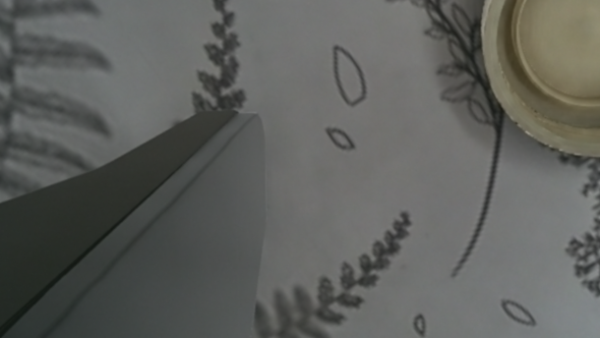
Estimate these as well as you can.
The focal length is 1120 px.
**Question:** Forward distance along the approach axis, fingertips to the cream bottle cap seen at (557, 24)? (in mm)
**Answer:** 43mm

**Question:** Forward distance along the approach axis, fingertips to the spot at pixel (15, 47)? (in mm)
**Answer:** 47mm

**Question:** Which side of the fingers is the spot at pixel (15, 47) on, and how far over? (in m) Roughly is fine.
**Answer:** 0.07m to the left

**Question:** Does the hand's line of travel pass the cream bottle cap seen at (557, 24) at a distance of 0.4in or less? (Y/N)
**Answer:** N

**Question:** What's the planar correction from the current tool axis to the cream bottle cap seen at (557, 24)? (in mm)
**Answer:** 9mm to the right, 19mm up

